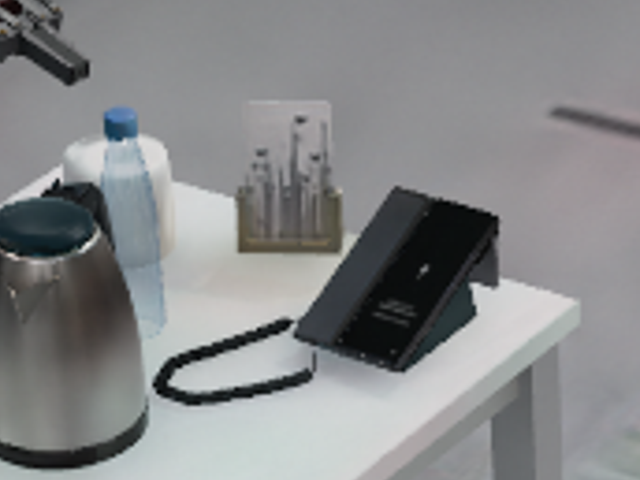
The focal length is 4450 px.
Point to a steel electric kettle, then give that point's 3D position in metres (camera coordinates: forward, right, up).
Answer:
(31, 344), at (3.950, -0.255, -0.092)

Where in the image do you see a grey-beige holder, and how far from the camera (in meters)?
(243, 240), 4.338 meters

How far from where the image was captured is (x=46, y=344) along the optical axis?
3948 millimetres

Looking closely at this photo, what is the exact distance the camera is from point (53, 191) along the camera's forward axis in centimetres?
403.4

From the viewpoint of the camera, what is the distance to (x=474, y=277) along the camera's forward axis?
4.225 meters

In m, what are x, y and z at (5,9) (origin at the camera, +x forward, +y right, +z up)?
(3.971, -0.280, 0.206)

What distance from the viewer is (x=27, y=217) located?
13.020ft

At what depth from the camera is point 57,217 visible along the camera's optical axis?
13.017 ft

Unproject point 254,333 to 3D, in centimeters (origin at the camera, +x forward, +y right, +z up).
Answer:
(418.5, -6.1, -8.7)

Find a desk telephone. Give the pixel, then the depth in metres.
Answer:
(414, 284), 4.148 metres

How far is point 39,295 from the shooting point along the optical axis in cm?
393.3

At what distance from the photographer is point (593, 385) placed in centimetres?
559.0

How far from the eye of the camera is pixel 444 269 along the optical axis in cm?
414.9
